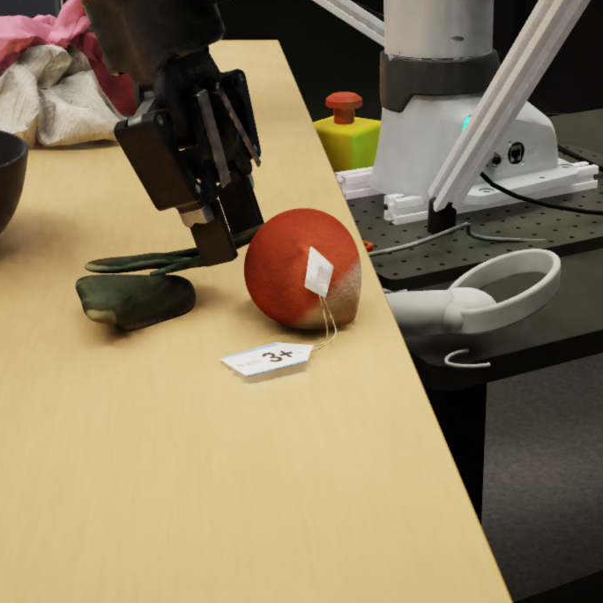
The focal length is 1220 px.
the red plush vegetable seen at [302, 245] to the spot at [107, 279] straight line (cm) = 13
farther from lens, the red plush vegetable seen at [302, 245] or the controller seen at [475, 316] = controller
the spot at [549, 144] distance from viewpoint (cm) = 128
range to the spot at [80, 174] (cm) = 105
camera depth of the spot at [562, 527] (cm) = 237
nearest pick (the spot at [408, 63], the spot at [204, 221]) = spot at [204, 221]
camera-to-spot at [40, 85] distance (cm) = 114
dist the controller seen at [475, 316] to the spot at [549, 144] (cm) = 42
